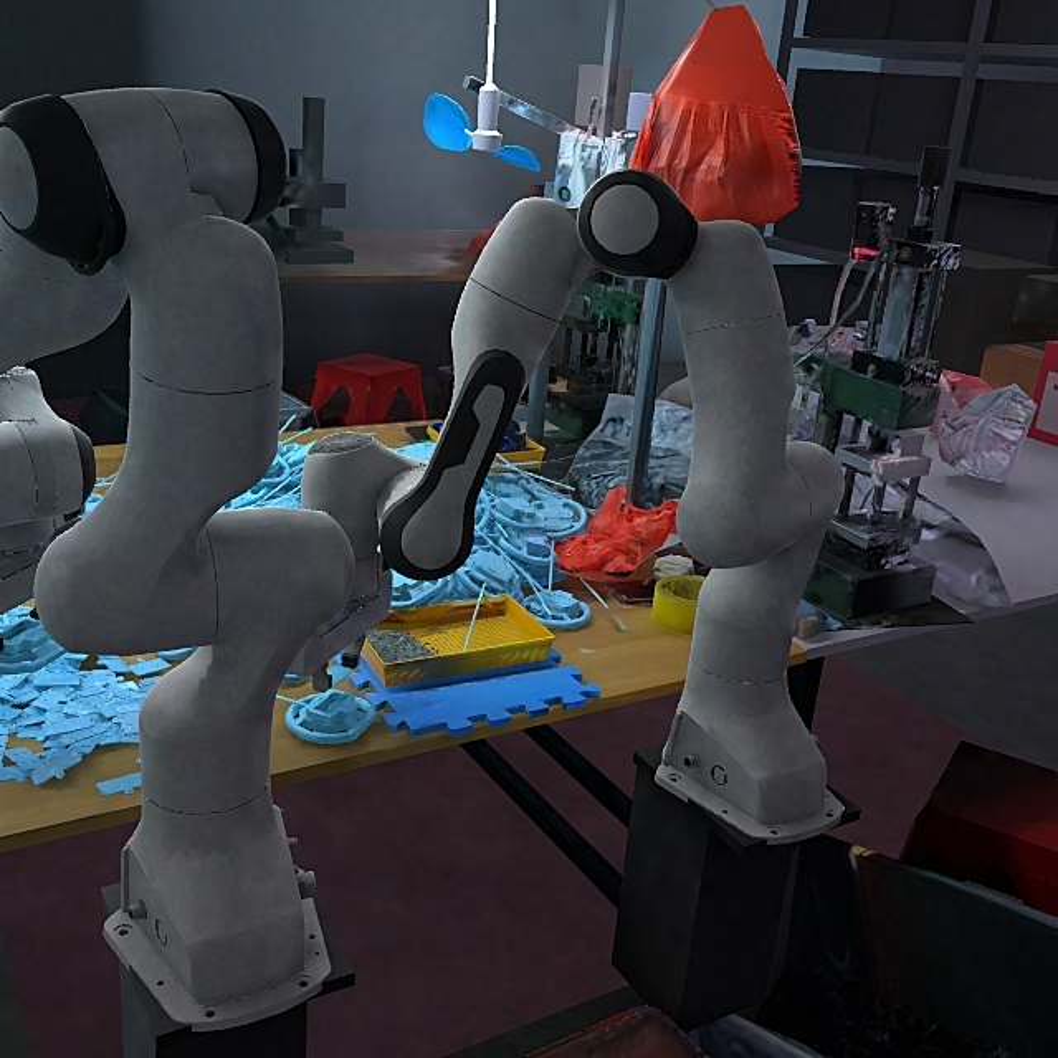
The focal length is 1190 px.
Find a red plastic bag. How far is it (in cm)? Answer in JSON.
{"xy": [622, 552], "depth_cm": 184.8}
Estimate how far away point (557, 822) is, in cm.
229.6
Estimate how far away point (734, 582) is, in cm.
131.1
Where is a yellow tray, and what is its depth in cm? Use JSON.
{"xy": [503, 617], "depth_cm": 172.0}
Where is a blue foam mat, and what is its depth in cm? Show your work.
Position in the image: (419, 706)
Endpoints: (365, 697), (598, 689)
Span in pixels = sqrt((598 - 365)^2 + (697 - 689)^2) = 233 px
Real span ≈ 30.1 cm
Depth = focal length * real span / span in pixels = 1190 * 30.1 / 233 = 153.7 cm
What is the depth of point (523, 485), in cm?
203.1
